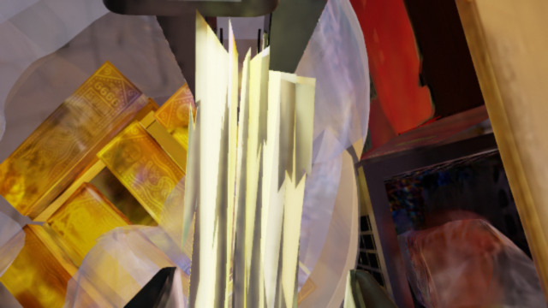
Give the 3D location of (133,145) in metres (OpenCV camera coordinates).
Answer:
(-0.161, -0.010, 0.583)

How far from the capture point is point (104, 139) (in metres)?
0.61

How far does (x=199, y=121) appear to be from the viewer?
9.7 centimetres

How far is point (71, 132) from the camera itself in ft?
1.92

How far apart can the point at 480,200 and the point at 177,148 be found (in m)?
0.51

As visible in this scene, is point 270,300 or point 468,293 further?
point 468,293

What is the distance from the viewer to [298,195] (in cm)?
8.0

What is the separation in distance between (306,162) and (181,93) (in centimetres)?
53.3

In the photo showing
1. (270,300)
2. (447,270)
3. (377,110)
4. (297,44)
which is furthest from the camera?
(377,110)

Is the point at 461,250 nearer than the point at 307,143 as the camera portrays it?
No

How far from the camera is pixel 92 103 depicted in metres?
0.59

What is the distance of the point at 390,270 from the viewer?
552 mm

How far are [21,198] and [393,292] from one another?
0.42m

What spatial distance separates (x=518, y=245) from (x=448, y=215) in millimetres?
121

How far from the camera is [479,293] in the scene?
61.4 cm

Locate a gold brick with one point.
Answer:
(146, 165)

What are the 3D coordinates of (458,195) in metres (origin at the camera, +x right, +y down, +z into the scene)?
(0.301, 0.068, 0.833)

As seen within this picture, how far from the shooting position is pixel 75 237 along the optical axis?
1.867ft
